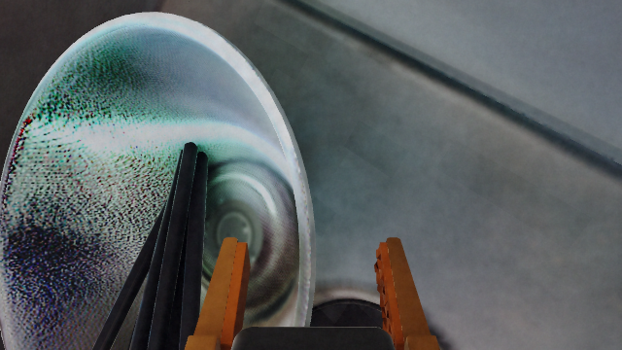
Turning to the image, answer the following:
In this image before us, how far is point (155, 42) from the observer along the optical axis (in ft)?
0.675

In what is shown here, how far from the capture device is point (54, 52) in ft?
0.951

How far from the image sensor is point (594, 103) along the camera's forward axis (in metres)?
0.131

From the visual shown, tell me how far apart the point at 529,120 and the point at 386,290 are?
0.113 m

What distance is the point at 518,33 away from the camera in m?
0.111

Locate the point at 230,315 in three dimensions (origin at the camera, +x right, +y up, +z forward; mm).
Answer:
(-21, -37, 117)

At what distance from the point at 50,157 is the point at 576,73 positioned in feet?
0.848

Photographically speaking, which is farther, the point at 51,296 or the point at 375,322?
the point at 51,296

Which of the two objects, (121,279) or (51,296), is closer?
(51,296)

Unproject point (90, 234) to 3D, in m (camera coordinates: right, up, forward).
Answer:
(-0.134, -0.036, 0.272)

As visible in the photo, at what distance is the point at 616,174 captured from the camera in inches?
6.93

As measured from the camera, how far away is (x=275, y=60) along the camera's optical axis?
0.265 m

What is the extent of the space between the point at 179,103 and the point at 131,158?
0.054 m

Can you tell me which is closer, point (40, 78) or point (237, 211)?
point (237, 211)

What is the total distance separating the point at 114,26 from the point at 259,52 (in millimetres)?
89

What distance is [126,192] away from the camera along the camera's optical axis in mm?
280

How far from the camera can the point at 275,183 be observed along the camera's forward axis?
0.257m
